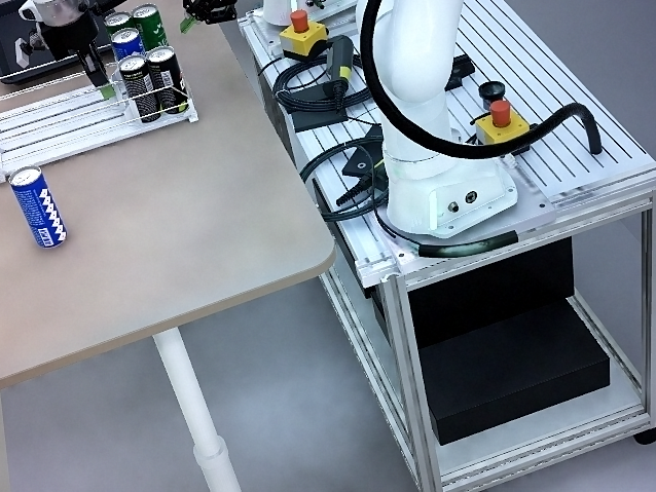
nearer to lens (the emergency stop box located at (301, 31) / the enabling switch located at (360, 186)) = enabling switch
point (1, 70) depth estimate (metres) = 2.3
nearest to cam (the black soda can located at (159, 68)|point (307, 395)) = black soda can located at (159, 68)
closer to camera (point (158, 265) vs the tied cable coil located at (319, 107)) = point (158, 265)
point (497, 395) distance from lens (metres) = 2.3
